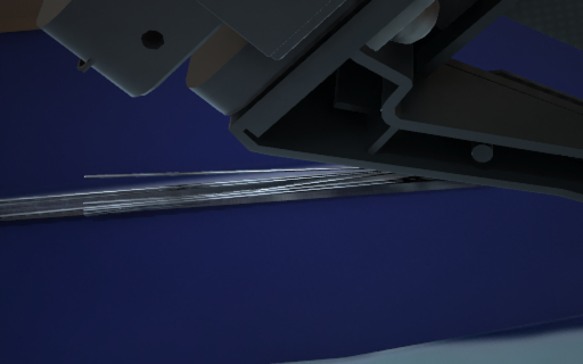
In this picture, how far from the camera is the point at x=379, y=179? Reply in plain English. From the lens, the point at x=379, y=179 is about 42.3cm away.
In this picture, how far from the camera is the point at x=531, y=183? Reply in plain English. From the lens, the point at x=531, y=183 is about 20.8cm away.
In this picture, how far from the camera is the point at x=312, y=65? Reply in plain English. From the lens, the point at x=312, y=65 is about 18.5cm away.
